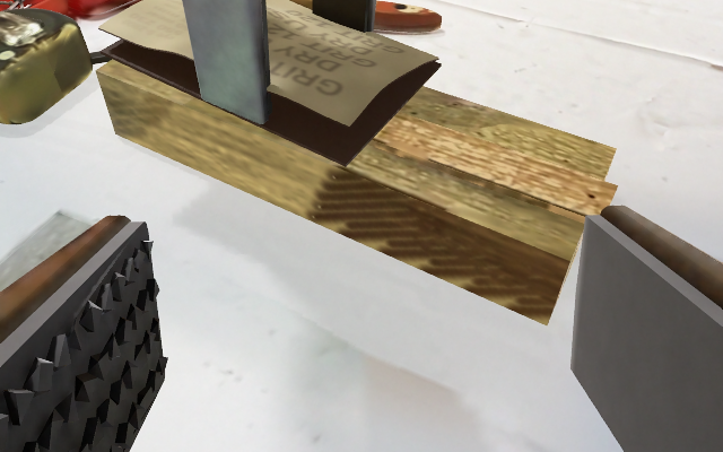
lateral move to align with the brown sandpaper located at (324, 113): Left 0.9cm.
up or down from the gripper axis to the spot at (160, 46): Up.
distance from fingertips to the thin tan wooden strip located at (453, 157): 15.3cm.
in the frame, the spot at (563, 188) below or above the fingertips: Above.
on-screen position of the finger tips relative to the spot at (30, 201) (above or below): Below.
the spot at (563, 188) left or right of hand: Right.
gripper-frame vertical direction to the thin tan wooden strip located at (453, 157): Down.
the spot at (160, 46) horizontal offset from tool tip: Left 6.6cm.
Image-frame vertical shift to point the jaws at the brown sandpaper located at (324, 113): Up.
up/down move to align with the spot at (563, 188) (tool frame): Down 1.9cm.
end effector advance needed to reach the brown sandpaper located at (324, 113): 11.2cm.
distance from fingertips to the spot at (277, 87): 12.5cm.
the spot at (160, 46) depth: 21.7cm.
